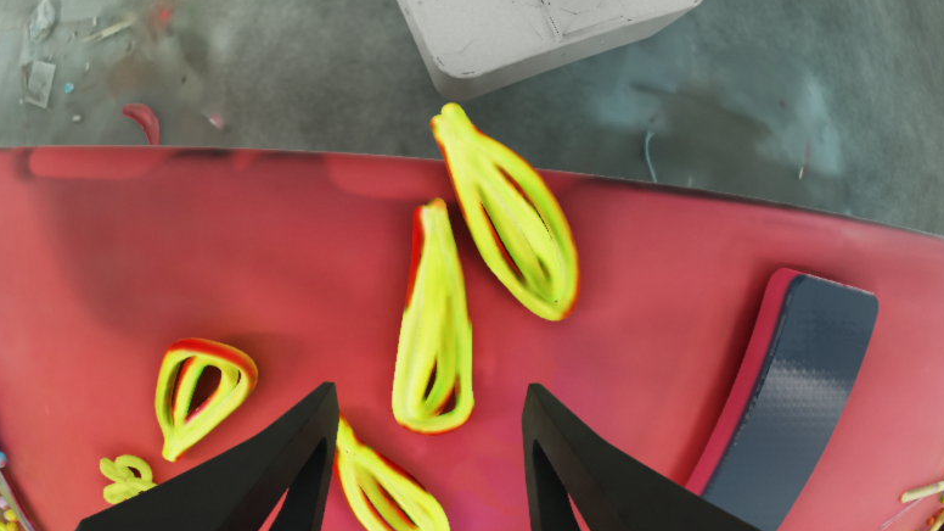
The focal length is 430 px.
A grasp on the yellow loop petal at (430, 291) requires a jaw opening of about 2 centimeters.
